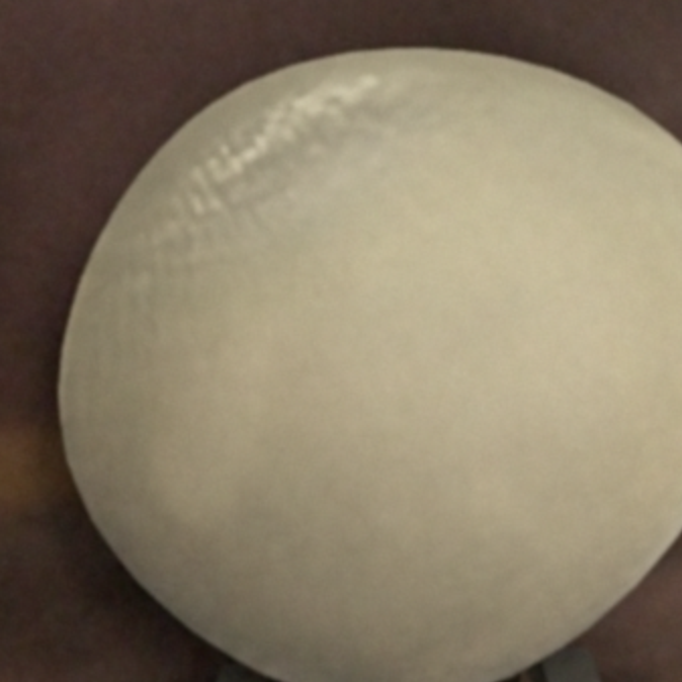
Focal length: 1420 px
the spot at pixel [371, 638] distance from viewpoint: 126 mm
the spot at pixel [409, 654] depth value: 128 mm
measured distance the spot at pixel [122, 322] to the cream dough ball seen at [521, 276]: 35 mm
